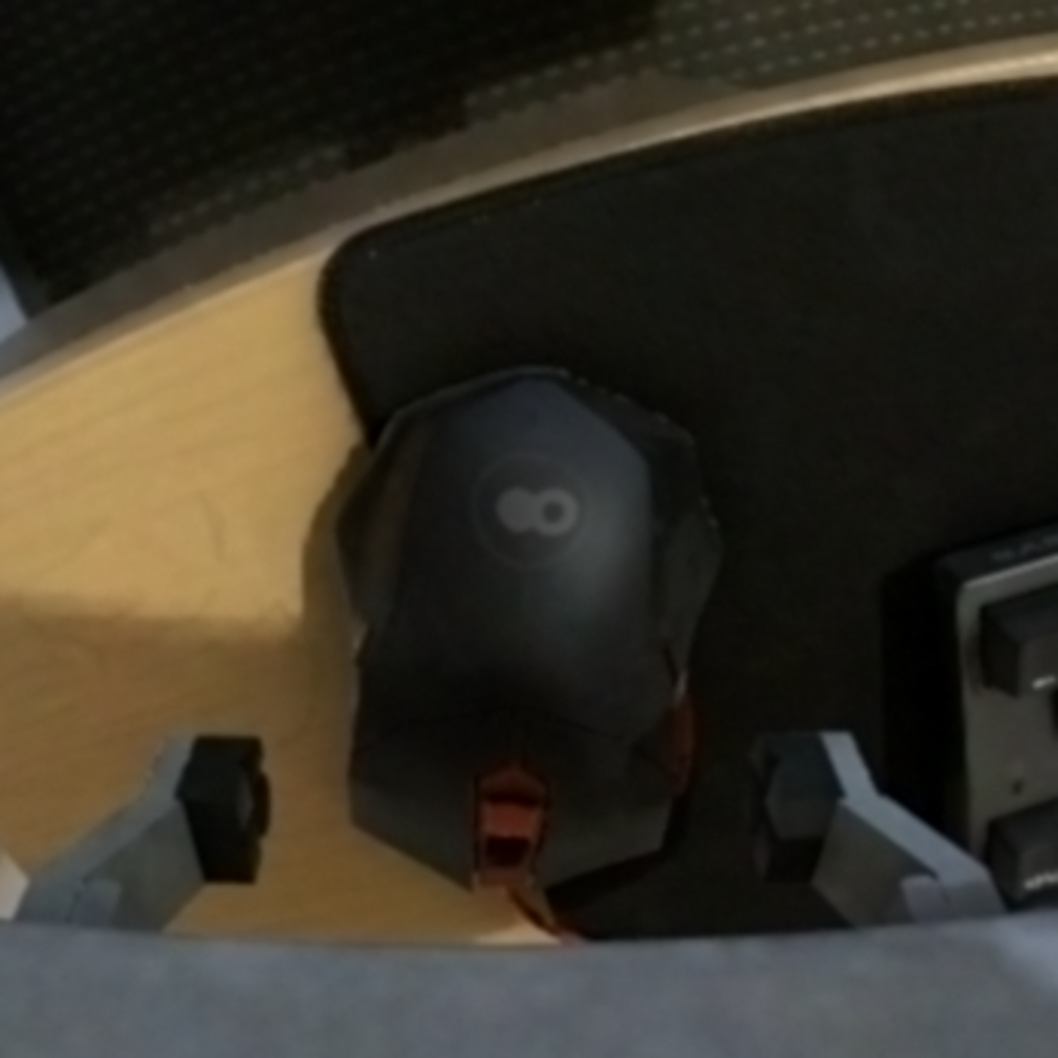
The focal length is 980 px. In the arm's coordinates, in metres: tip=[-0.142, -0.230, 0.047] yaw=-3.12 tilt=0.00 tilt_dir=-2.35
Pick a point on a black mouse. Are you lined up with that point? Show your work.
Black mouse: at (554, 624)
Spot straight below the gripper: (508, 728)
Offset right in the image: about 0.006 m
Offset up in the image: about 0.019 m
Image right, in the arm's axes = (cos(yaw), sin(yaw)) = (cos(-3.12), sin(-3.12)) = (-1.000, -0.022)
Image up, in the arm's axes = (-sin(yaw), cos(yaw)) = (0.022, -1.000)
Move = offset right * image right + offset up * image up = 0.006 * (-1.000, -0.022) + 0.019 * (0.022, -1.000) = (-0.006, -0.019) m
Goal = tip + move = (-0.142, -0.230) + (-0.006, -0.019) = (-0.148, -0.249) m
Length of the move = sqrt((-0.006)^2 + (-0.019)^2) = 0.01992 m
Lined up (within 0.02 m)? 0.01992 < 0.02, so yes
